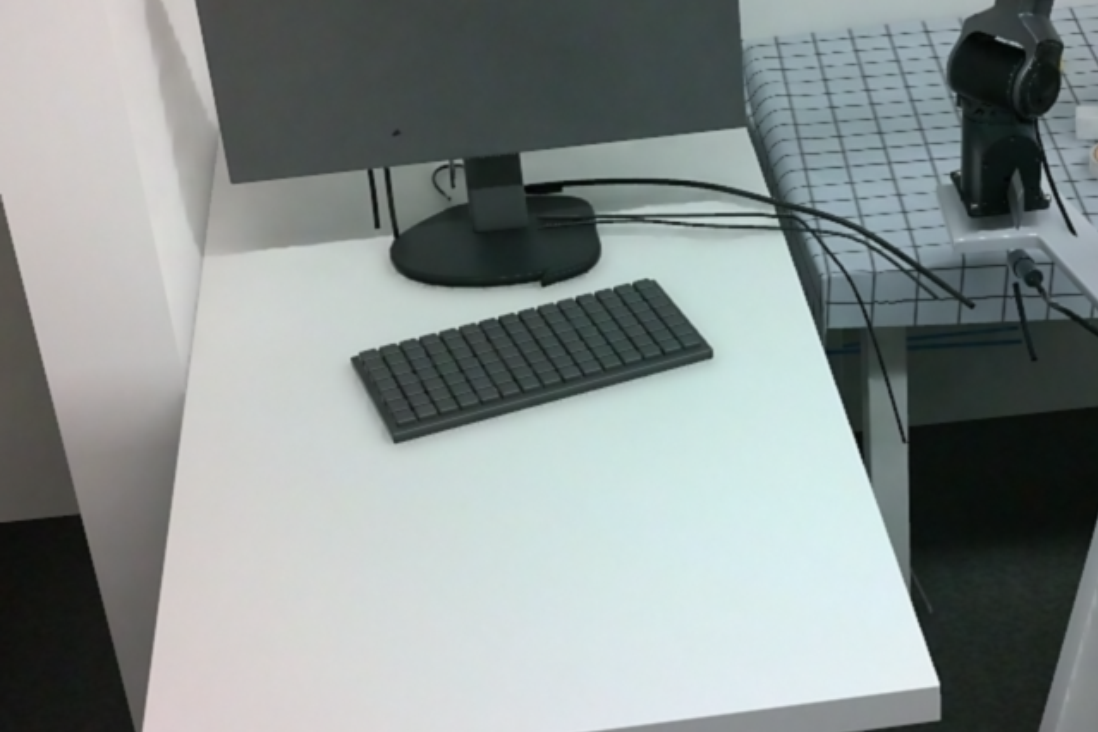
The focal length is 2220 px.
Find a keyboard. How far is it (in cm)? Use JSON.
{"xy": [617, 329], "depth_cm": 201.2}
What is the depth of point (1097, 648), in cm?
223.9
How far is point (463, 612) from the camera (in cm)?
169.7
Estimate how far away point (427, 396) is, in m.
1.936
